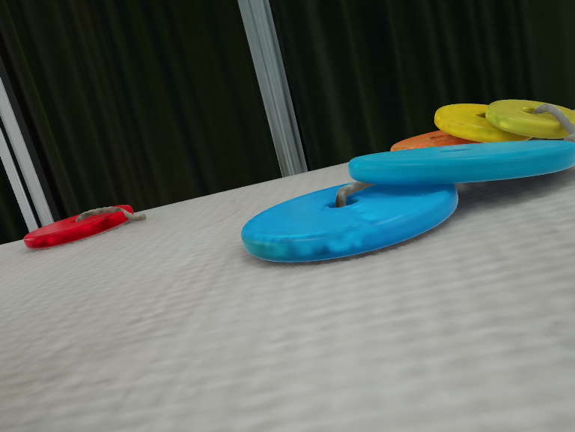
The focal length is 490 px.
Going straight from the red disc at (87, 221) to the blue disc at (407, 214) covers 32 centimeters.
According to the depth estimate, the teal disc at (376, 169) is 24 centimeters from the camera.
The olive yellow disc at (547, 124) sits 32 centimeters from the camera.
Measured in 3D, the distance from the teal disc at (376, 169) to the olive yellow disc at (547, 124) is 15 centimeters.
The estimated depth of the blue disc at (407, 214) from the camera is 20 centimeters.
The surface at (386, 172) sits 24 centimeters from the camera.
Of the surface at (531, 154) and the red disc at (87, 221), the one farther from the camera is the red disc at (87, 221).
